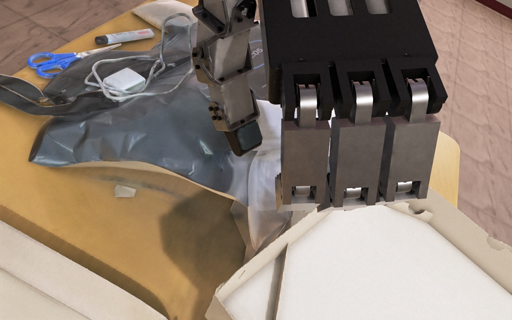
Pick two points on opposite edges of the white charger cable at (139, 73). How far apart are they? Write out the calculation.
Physical span ~ 15.2 cm
Endpoints: (105, 95), (191, 41)
Span in the image = sqrt((191 - 105)**2 + (95 - 41)**2) = 102 px
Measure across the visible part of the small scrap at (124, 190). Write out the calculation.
Physical span ~ 2.8 cm
Endpoints: (114, 190), (135, 191)
Span in the image = sqrt((135 - 114)**2 + (191 - 190)**2) = 21 px
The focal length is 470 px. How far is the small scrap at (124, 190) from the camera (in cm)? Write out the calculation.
Distance = focal length * physical span / span in the image = 470 * 2.8 / 21 = 62.7 cm
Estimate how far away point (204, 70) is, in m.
0.35
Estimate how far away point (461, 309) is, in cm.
53.6
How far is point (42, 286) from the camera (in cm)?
49.7
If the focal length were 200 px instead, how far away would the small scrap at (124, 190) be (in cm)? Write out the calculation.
Distance = focal length * physical span / span in the image = 200 * 2.8 / 21 = 26.7 cm
